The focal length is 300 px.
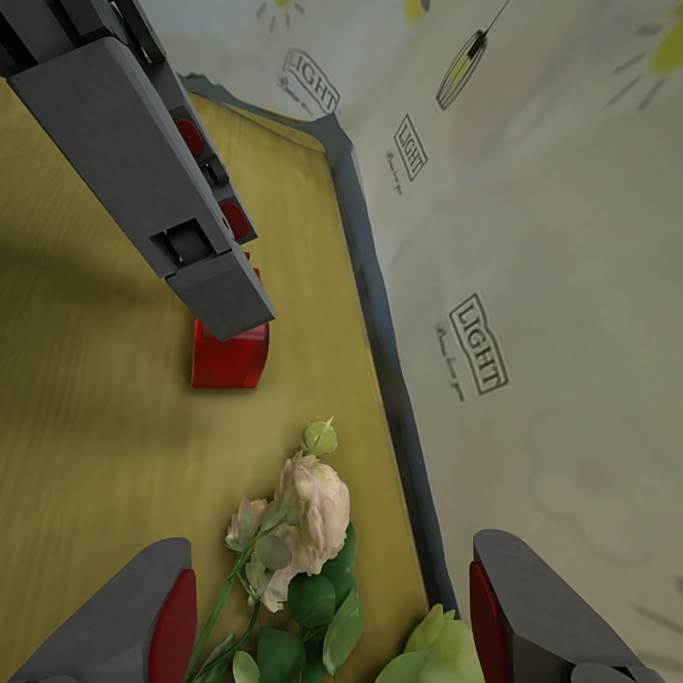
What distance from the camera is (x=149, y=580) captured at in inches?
3.89

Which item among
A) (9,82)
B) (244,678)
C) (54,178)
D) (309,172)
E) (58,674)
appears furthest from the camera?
(309,172)

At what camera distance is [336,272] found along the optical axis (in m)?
0.43

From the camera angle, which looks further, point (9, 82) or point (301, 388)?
point (301, 388)

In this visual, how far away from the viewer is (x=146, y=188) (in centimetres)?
11.7

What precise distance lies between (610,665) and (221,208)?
29.0cm

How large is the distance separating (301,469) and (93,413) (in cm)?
17.2

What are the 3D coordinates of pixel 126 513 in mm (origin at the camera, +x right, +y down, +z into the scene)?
(-153, 123, 215)

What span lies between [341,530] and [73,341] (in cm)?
26.4

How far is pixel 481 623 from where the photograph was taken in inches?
3.82

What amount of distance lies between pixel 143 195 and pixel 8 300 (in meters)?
0.24

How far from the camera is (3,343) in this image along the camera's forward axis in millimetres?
233

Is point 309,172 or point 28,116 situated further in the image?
point 309,172

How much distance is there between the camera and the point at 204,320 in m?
0.16

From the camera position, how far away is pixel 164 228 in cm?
12.6

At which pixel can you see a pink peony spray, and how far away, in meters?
(310, 531), 0.194 meters

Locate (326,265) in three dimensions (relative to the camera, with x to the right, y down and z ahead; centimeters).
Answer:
(-2.1, -10.8, 42.7)

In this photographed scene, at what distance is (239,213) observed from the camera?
243 mm
